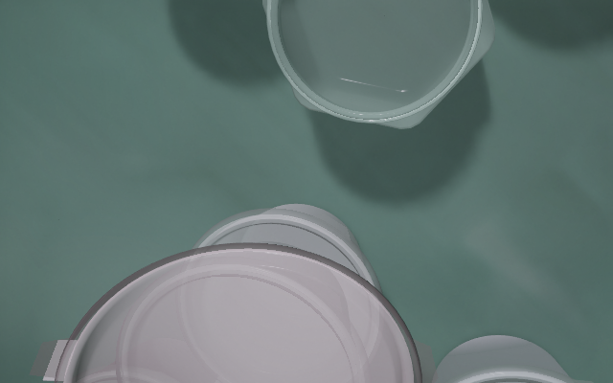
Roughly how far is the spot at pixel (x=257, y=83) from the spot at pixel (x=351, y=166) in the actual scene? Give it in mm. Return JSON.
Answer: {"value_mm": 47}
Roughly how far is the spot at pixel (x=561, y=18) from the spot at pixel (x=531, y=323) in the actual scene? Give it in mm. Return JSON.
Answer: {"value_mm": 114}
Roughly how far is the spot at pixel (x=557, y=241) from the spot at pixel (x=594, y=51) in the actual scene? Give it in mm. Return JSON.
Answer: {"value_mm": 69}
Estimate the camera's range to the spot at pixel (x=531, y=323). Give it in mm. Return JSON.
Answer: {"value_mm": 240}
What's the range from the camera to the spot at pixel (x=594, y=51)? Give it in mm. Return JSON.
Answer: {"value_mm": 210}
